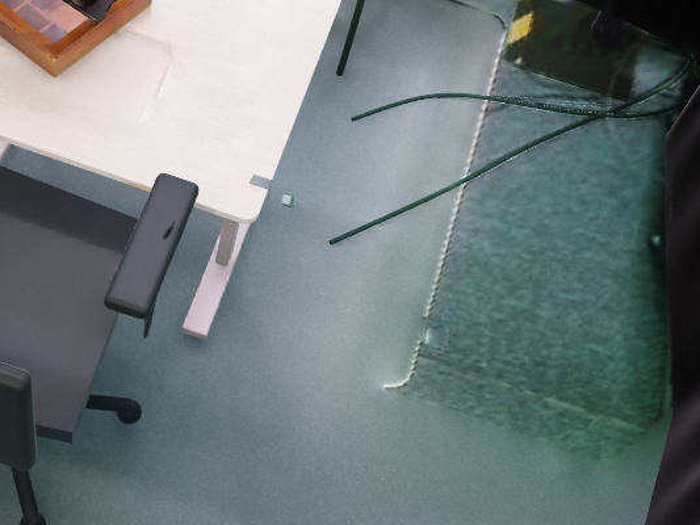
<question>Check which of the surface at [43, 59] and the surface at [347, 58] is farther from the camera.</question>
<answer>the surface at [347, 58]</answer>
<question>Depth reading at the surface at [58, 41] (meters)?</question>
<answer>2.13 m</answer>
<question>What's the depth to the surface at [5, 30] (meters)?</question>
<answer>2.16 m</answer>
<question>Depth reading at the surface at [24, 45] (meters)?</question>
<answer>2.15 m</answer>
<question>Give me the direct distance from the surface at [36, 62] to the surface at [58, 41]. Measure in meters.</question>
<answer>0.07 m</answer>
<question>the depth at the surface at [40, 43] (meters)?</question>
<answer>2.12 m</answer>
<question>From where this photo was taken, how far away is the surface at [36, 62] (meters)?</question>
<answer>2.17 m</answer>
